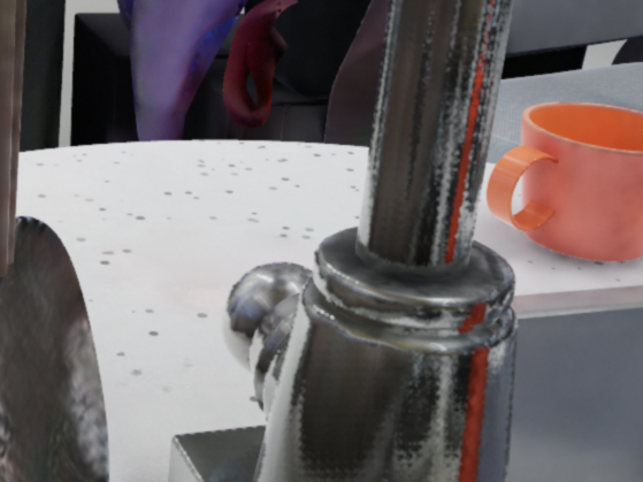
> I'd like to know which is nearer the camera: the faucet at <439, 4> or the hanging ladle at <15, 351>. Reply in plain English.
In the comparison between the faucet at <439, 4> and the hanging ladle at <15, 351>, the closer to the camera is the hanging ladle.
> How far back is point <580, 194> relative to point <0, 139>, as seen by the camera (centimeters)? Reply in plain English.
Taking point <0, 139> as the reference, point <580, 194> is farther away by 29.6 cm.
> Determine whether the orange cup at <594, 185> or point <231, 469> is closer to the camera. Reply in plain English.
In this photo, of the orange cup at <594, 185> and point <231, 469>, the one closer to the camera is point <231, 469>.
> is point <495, 402> closer than 30 cm to the camera
Yes
